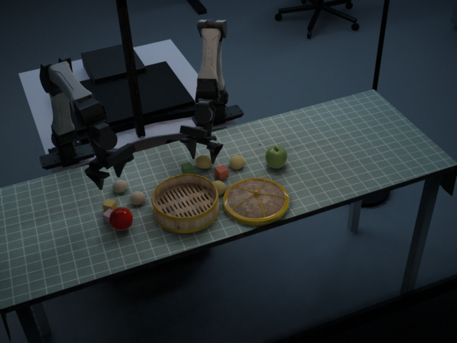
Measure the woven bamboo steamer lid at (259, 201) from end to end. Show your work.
Physical size ≈ 21.8 cm
Edge pixels: (223, 201), (289, 201)
Size in the image = 289 − 223 = 66 px
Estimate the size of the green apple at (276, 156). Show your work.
Physical size ≈ 8.3 cm
Edge pixels: (276, 145), (276, 168)
Size in the image = 168 − 145 = 23 px
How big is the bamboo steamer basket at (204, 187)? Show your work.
Physical size ≈ 21.0 cm
Edge pixels: (153, 207), (218, 199)
Size in the image = √((218 − 153)² + (207 − 199)²) = 65 px
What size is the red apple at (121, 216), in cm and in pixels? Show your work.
Physical size ≈ 7.3 cm
Edge pixels: (121, 207), (121, 230)
Size in the image = 230 − 207 = 23 px
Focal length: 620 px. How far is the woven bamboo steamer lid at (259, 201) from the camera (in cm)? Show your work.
Distance from the camera = focal length × physical size / size in the image = 620 × 21.8 / 66 = 204.8 cm
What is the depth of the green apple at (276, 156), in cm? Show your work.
Distance from the camera = focal length × physical size / size in the image = 620 × 8.3 / 23 = 223.7 cm
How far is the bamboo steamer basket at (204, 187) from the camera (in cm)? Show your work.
Distance from the camera = focal length × physical size / size in the image = 620 × 21.0 / 65 = 200.3 cm
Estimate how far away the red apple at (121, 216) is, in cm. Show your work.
Distance from the camera = focal length × physical size / size in the image = 620 × 7.3 / 23 = 196.8 cm
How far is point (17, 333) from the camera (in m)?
2.62
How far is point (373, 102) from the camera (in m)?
2.54
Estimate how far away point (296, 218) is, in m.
2.06
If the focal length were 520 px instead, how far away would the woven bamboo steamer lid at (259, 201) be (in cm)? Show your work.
Distance from the camera = focal length × physical size / size in the image = 520 × 21.8 / 66 = 171.8 cm
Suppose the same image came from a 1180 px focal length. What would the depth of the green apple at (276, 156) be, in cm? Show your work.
Distance from the camera = focal length × physical size / size in the image = 1180 × 8.3 / 23 = 425.8 cm
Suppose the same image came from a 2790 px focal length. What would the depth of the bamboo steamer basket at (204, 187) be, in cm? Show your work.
Distance from the camera = focal length × physical size / size in the image = 2790 × 21.0 / 65 = 901.4 cm
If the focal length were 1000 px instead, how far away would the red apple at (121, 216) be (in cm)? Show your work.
Distance from the camera = focal length × physical size / size in the image = 1000 × 7.3 / 23 = 317.4 cm
